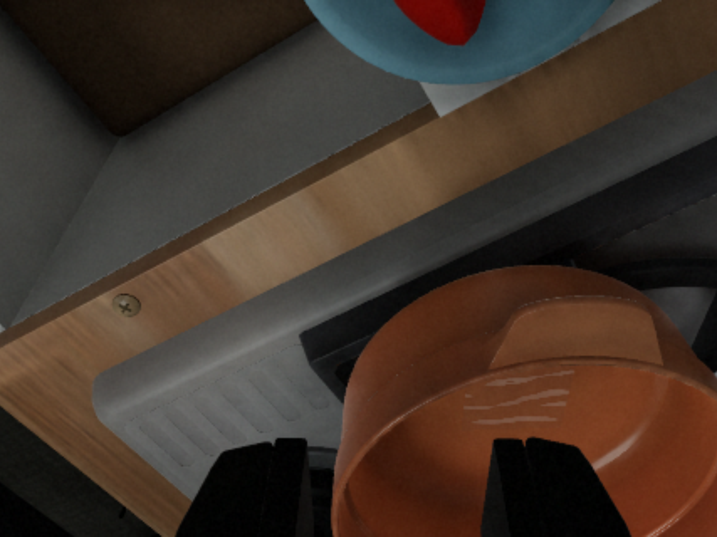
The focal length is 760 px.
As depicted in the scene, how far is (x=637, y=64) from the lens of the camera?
177 mm

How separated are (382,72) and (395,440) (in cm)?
10.8

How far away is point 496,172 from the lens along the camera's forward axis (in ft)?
0.635

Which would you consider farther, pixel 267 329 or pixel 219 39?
pixel 219 39

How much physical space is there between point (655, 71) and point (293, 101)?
4.69 inches

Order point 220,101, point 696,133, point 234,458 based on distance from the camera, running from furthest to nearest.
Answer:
1. point 220,101
2. point 696,133
3. point 234,458

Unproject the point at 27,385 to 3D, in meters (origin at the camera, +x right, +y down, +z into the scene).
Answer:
(-0.102, 0.036, 0.238)

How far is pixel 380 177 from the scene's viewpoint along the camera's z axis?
0.639ft

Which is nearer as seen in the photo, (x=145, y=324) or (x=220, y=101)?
(x=145, y=324)

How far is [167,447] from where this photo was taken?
0.772 feet

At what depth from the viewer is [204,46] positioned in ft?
1.023

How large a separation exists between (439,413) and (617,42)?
9.8 centimetres

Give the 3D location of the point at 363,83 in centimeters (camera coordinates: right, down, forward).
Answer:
(0.2, -5.6, 23.1)

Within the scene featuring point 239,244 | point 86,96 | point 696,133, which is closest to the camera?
point 696,133

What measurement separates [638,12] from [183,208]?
0.138 metres

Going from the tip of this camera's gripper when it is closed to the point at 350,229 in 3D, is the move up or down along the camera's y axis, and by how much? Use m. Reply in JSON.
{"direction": "up", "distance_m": 0.048}

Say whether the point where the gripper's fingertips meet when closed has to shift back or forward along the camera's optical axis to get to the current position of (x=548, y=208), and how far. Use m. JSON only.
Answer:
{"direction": "forward", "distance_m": 0.065}

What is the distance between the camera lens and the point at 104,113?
32.9cm

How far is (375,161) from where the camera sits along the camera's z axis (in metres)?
0.192

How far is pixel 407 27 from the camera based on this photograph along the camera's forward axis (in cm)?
16.5

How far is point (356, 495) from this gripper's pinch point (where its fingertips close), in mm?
63

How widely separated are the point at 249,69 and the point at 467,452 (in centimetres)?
18.6

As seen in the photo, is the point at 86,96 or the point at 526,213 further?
the point at 86,96

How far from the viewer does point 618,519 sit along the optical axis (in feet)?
0.327

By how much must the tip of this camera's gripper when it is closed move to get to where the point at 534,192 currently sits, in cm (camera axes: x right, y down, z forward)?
(3.7, -5.6, 6.6)

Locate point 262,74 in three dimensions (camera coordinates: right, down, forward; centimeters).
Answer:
(-3.7, -7.5, 29.7)
